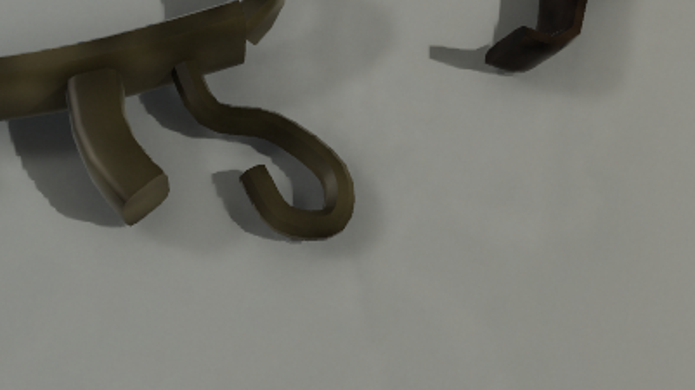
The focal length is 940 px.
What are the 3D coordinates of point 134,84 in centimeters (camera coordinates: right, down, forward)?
(-4.2, -2.2, 18.5)

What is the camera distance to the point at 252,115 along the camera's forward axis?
0.185 m

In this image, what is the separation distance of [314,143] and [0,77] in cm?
6.1

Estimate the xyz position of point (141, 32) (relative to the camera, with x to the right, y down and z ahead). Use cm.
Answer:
(-3.9, -3.1, 17.6)

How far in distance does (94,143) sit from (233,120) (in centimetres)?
2.8

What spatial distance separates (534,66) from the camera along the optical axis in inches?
7.90

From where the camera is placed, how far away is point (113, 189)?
169mm

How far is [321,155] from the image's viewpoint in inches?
7.27

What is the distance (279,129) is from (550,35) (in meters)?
0.056

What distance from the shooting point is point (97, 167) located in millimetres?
170

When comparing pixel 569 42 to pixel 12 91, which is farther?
pixel 569 42

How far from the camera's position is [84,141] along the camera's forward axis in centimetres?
17.1

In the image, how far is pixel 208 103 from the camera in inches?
7.22

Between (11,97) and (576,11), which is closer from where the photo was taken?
(11,97)

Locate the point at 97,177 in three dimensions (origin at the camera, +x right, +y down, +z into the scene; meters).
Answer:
(-0.046, -0.003, 0.171)

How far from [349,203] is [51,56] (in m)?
0.063

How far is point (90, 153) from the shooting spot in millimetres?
170

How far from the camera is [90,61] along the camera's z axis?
0.174m

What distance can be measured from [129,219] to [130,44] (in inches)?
1.29

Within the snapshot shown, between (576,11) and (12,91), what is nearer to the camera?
(12,91)

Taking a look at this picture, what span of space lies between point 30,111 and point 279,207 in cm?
5.3
